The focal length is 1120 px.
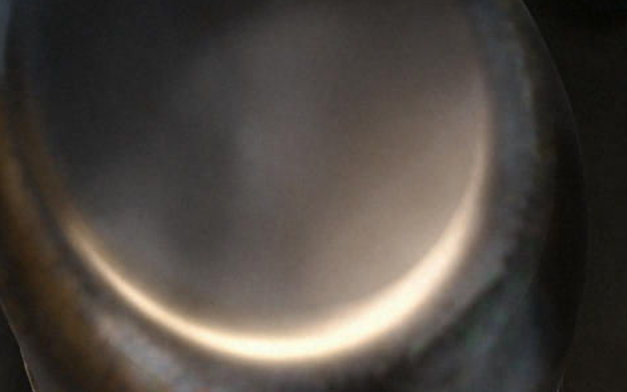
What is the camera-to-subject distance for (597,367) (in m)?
0.156

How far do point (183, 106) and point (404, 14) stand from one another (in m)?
0.023

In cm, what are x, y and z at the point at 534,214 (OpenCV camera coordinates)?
(2.0, 0.2, 10.1)

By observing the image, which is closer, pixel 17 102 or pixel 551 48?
pixel 17 102

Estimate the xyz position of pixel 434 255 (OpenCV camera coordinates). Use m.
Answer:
(0.011, 0.005, 0.098)

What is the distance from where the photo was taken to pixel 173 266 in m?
0.097

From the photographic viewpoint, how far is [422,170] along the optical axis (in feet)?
0.331

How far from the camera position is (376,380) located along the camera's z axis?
9.5cm

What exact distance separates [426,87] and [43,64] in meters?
0.036

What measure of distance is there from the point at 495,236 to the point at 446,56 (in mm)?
18

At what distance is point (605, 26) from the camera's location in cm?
17.4

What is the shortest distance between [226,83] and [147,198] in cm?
1.3

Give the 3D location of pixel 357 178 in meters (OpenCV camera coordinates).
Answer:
(0.004, -0.002, 0.100)

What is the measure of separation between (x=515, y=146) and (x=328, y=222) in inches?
0.73

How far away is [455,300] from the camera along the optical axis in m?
0.097

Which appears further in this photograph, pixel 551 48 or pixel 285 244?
pixel 551 48

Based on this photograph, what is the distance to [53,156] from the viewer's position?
0.101m

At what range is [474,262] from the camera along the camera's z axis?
98 mm

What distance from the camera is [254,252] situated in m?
0.098

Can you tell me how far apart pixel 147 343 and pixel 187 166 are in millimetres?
16
